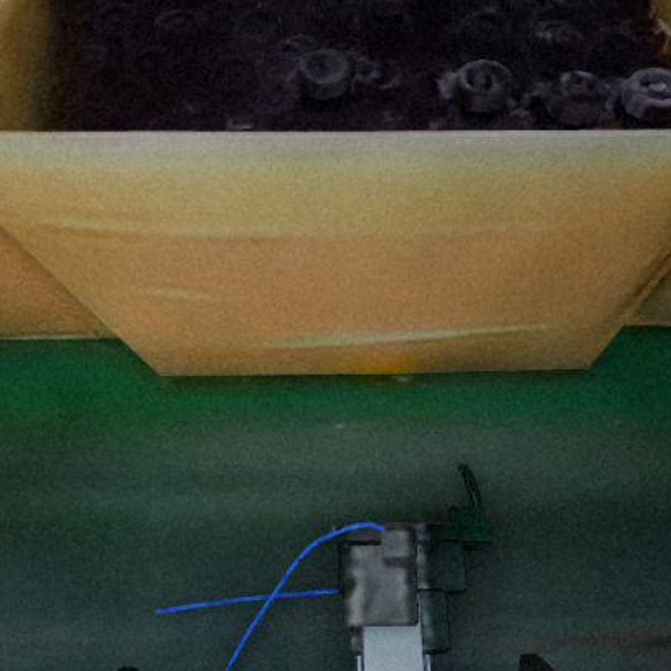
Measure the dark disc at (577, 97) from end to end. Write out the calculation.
Real span ≈ 2.1 cm
Edge pixels: (547, 92), (604, 103)
Apparent span = √((604 − 547)² + (103 − 92)²) = 58 px
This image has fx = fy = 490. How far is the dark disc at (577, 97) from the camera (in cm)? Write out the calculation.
Depth = focal length × real span / apparent span = 490 × 2.1 / 58 = 17.7 cm
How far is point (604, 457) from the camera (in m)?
0.297
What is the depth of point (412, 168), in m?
0.177
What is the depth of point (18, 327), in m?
0.312
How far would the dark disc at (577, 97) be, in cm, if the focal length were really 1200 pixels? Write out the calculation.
Depth = focal length × real span / apparent span = 1200 × 2.1 / 58 = 43.4 cm
